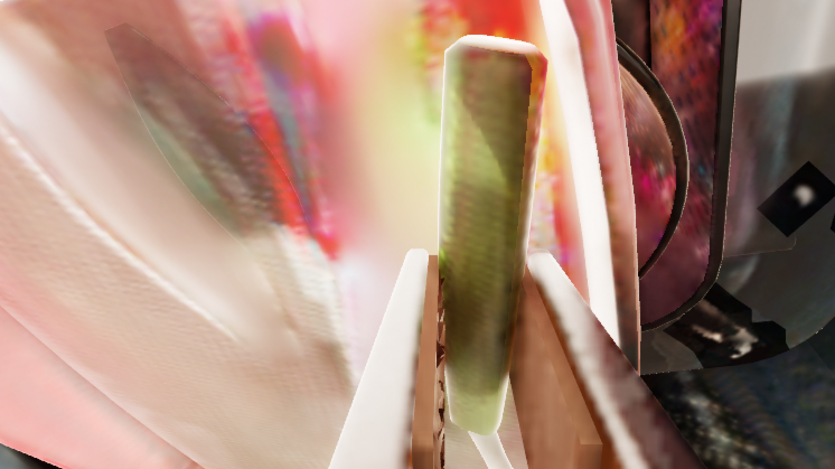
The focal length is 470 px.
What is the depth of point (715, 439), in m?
0.217
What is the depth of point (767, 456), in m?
0.208
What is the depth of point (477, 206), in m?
0.069
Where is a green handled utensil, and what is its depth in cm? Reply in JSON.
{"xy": [474, 152], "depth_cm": 6.4}
